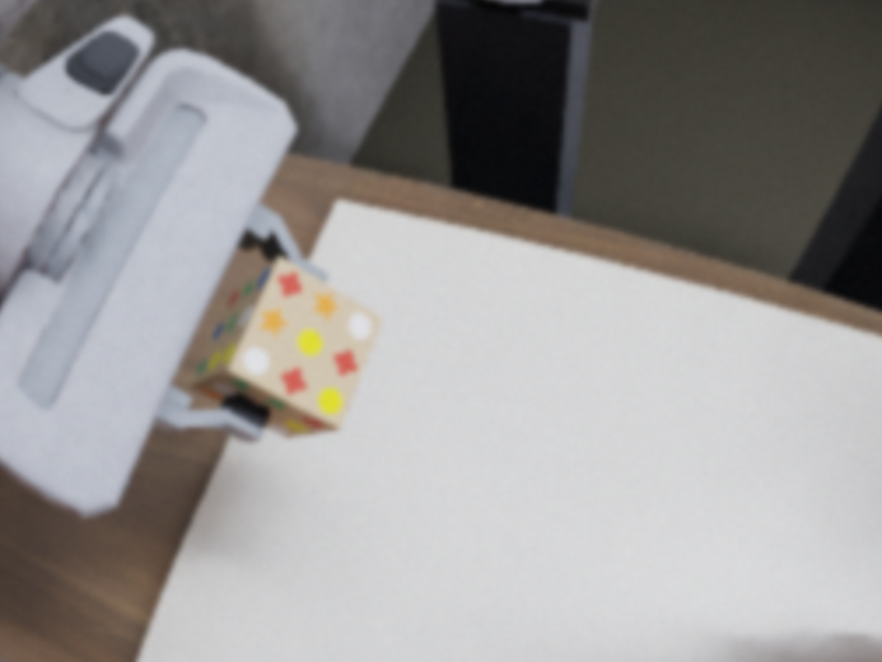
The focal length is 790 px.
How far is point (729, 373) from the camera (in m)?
0.53
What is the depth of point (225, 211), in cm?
32.1
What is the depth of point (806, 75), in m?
1.78
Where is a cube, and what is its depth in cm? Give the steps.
Position in the image: (278, 359)
Endpoints: (263, 405), (324, 284)
Size in pixels = √((324 - 263)² + (405 - 284)²) = 136 px
Physical size ≈ 5.7 cm
Depth = focal length × physical size / size in pixels = 790 × 5.7 / 136 = 33.1 cm
